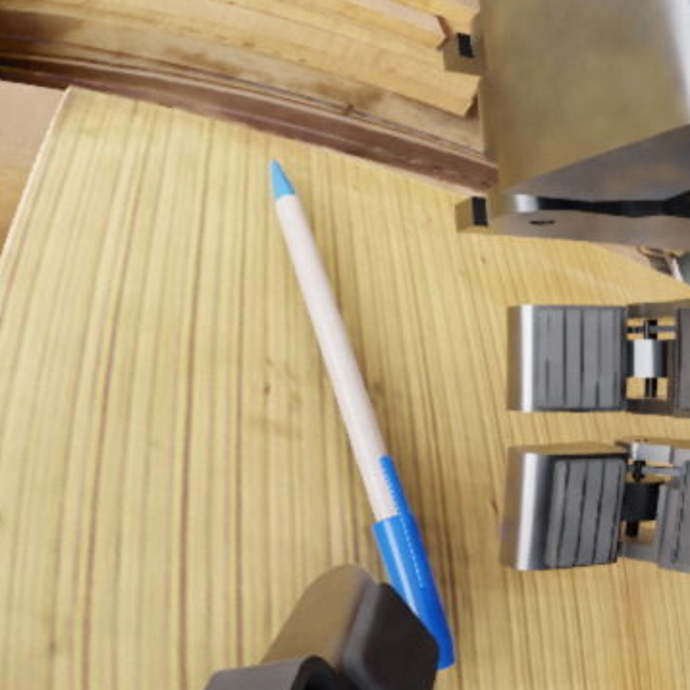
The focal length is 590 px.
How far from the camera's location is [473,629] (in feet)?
0.43

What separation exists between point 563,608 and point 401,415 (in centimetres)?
7.2

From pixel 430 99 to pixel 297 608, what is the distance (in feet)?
3.57

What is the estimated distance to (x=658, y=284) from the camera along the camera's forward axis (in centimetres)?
25.3

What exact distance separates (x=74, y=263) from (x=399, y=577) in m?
0.10

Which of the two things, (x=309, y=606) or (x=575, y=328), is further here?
(x=575, y=328)

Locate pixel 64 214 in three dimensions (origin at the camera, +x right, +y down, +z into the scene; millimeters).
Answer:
(-70, -33, 134)

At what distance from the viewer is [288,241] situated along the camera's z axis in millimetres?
159

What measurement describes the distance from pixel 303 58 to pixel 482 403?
0.93 m

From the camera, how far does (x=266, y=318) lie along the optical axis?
0.15m

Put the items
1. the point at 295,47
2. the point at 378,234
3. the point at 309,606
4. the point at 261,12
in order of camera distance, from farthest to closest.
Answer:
the point at 295,47, the point at 261,12, the point at 378,234, the point at 309,606

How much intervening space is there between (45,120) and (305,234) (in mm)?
524

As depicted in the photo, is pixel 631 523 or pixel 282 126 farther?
pixel 282 126

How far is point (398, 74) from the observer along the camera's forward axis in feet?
3.23

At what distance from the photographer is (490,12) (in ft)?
0.17

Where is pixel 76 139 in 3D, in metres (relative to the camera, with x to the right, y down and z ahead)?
(-0.075, -0.058, 0.147)

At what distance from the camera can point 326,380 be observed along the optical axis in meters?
0.15

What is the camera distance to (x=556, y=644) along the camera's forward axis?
138mm

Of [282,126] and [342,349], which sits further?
[282,126]

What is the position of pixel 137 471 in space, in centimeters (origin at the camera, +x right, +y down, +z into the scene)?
(-4.2, 2.6, 11.4)

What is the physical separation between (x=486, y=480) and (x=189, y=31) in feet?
3.03

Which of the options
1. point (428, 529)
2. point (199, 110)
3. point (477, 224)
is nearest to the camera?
point (477, 224)

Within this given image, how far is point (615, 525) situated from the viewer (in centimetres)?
10.2
